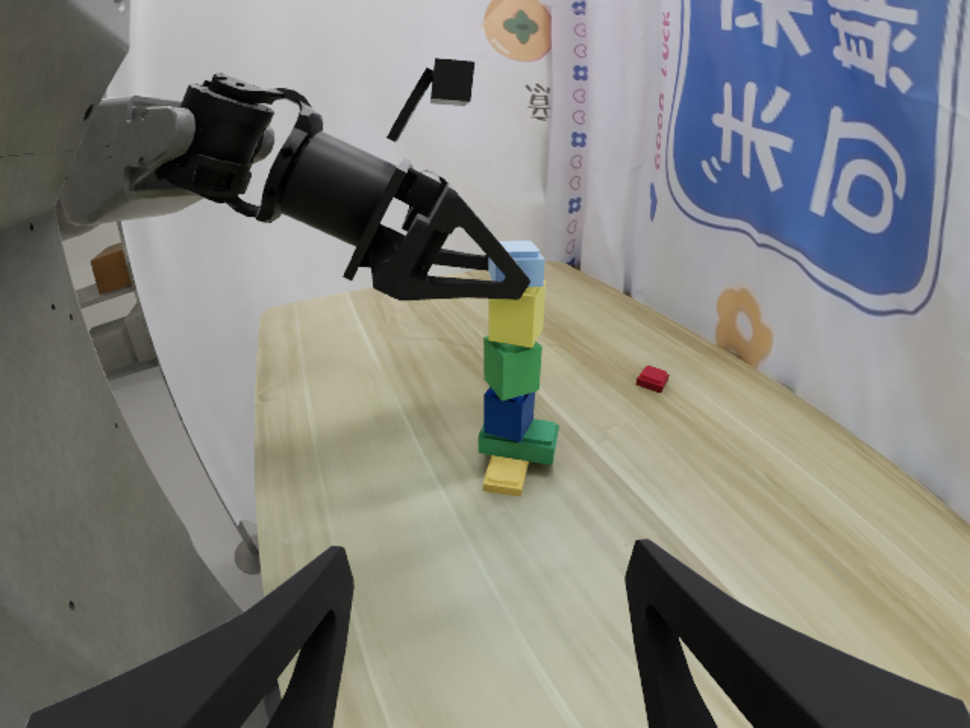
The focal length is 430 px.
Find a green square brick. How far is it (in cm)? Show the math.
Location: (519, 370)
Edges: (483, 367), (541, 371)
Size in pixels = √((541 - 483)² + (371 - 367)²) = 58 px
Actual size ≈ 4.4 cm
Distance from the camera = focal length × actual size / size in pixels = 430 × 4.4 / 58 = 32.6 cm
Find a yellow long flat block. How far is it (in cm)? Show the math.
Location: (505, 473)
Edges: (486, 473), (524, 479)
Size in pixels = √((524 - 486)² + (479 - 473)²) = 38 px
Actual size ≈ 3.1 cm
Distance from the camera = focal length × actual size / size in pixels = 430 × 3.1 / 38 = 35.1 cm
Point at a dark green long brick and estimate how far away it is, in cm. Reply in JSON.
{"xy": [543, 440], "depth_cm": 34.1}
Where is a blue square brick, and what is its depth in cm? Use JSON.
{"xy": [503, 419], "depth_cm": 33.4}
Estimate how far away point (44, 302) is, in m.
0.136
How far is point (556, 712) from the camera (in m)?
0.187
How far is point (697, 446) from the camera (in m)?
0.381
